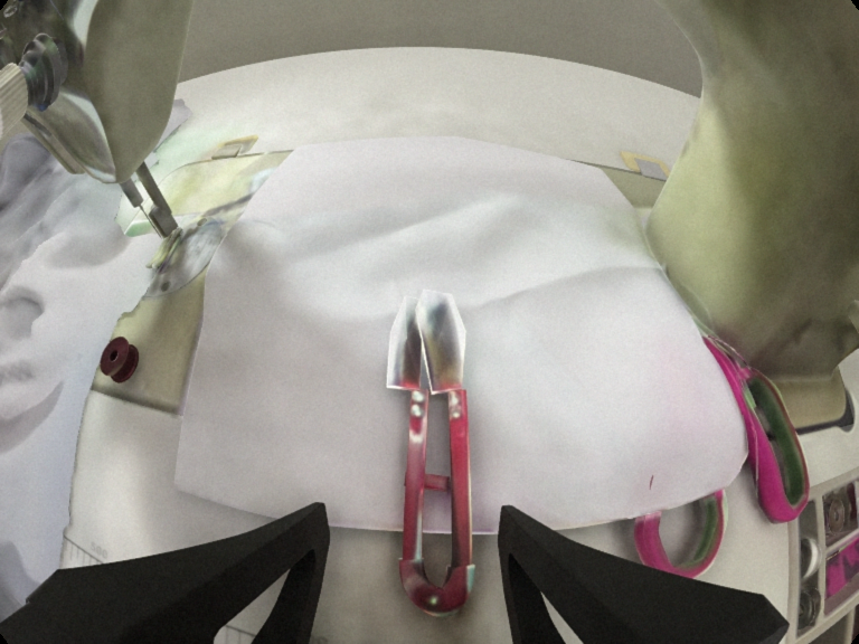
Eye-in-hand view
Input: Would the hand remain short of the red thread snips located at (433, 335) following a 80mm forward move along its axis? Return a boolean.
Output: False
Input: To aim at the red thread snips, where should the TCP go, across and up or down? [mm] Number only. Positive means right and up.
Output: [6, 47]
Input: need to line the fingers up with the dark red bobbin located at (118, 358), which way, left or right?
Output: left
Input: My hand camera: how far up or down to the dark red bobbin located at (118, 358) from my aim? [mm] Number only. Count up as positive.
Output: 36
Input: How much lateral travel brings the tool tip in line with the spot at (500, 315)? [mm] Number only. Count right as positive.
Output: 32
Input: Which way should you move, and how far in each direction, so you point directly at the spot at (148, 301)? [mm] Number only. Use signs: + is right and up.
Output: [-143, 59]
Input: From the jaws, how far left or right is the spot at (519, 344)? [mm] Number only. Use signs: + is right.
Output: 38
